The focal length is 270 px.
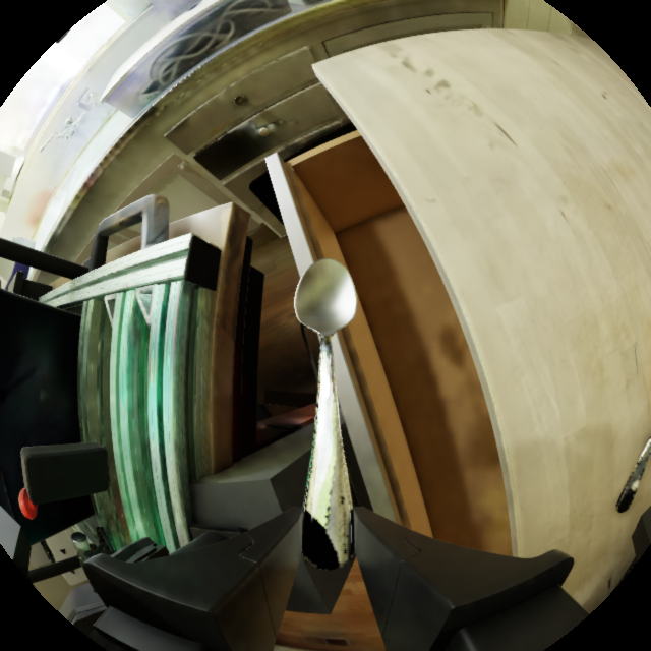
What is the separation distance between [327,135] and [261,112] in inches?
8.25

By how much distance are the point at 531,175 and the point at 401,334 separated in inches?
11.07

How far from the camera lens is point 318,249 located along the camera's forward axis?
251mm

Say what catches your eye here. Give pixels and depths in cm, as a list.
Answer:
- silver spoon (322,525): 8.0 cm

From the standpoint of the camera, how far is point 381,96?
0.20m

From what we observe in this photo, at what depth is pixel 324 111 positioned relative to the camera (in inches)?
25.30

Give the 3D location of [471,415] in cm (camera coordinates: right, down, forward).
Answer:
(21.2, 13.1, 33.8)

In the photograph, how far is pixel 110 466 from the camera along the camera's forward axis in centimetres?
25.0

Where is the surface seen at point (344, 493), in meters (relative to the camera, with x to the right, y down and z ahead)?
(0.007, 0.064, 0.089)

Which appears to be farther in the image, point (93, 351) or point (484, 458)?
point (484, 458)

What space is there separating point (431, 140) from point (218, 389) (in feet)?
0.93

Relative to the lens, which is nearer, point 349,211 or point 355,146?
point 355,146

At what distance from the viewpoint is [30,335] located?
7.49 inches

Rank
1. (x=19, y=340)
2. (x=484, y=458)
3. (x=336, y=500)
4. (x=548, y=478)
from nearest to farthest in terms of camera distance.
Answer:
(x=336, y=500) → (x=548, y=478) → (x=19, y=340) → (x=484, y=458)

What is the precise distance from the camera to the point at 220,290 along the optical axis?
0.23 metres

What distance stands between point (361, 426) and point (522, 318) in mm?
142

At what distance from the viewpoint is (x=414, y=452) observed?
35.8 cm

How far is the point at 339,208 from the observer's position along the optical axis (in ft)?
1.26
